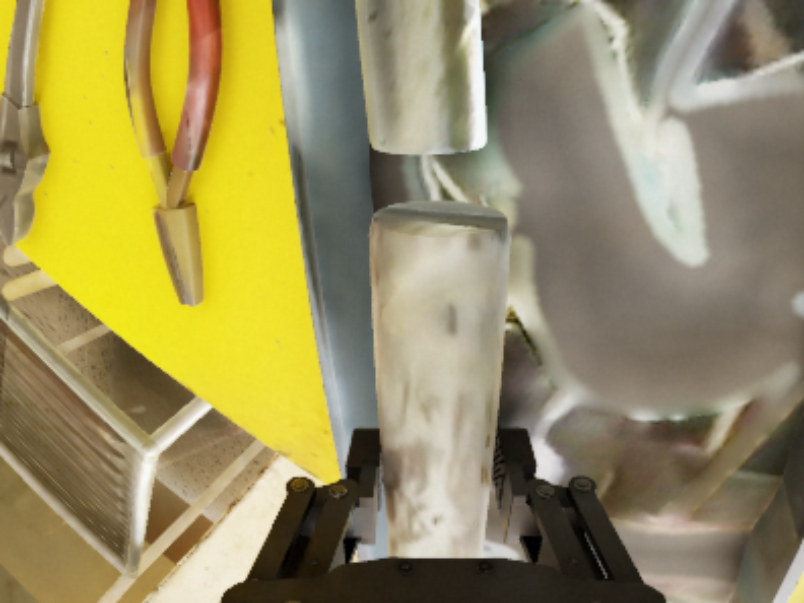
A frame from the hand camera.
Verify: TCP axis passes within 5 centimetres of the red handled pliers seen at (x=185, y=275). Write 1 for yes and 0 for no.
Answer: 0
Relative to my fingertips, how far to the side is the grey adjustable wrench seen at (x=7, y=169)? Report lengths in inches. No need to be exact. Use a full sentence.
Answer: Laterally, the grey adjustable wrench seen at (x=7, y=169) lies away from the gripper tips by 11 inches left.
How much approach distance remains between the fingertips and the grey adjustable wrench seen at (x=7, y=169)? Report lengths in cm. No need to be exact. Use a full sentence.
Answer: Along the gripper's pointing direction, the grey adjustable wrench seen at (x=7, y=169) lies ahead of the fingertips by 18 centimetres.
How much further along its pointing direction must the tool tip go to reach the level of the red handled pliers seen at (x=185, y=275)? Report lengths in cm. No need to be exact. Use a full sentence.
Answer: The forward offset of the red handled pliers seen at (x=185, y=275) from the gripper's fingertips along the approach axis is 14 centimetres.
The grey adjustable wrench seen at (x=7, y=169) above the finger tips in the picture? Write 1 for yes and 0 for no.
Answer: 1.
